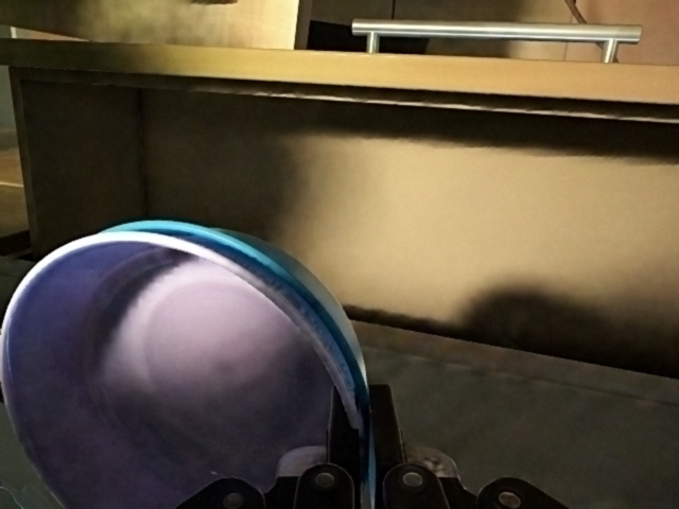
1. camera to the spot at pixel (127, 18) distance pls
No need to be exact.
47 centimeters
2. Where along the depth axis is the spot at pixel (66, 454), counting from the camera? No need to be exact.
18 centimeters
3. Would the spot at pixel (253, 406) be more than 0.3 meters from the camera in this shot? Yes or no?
no
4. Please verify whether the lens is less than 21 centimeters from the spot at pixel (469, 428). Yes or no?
no
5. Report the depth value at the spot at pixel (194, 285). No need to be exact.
17 centimeters
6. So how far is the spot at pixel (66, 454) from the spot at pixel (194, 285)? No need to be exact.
7 centimeters
